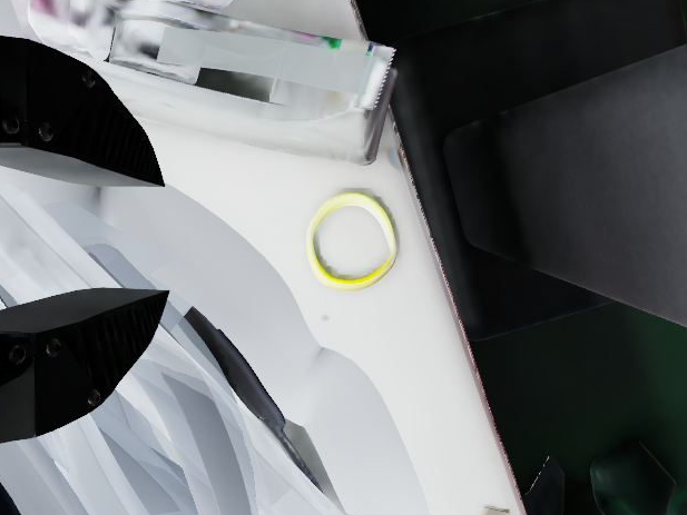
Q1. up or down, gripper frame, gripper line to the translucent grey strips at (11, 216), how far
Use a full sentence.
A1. Aligning the fingers with the translucent grey strips at (11, 216), as seen in the wrist camera, takes a vertical move of 10 mm up.

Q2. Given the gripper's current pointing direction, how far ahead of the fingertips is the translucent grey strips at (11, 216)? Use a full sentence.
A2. The approach-axis offset between the TCP and the translucent grey strips at (11, 216) is 93 mm.

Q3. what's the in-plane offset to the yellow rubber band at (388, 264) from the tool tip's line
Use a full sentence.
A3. For the TCP to aim directly at the yellow rubber band at (388, 264), the required in-plane correction is 68 mm right and 18 mm down.

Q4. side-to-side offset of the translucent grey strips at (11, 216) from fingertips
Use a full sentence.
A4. Measured sideways from the fingers, the position of the translucent grey strips at (11, 216) is 116 mm left.

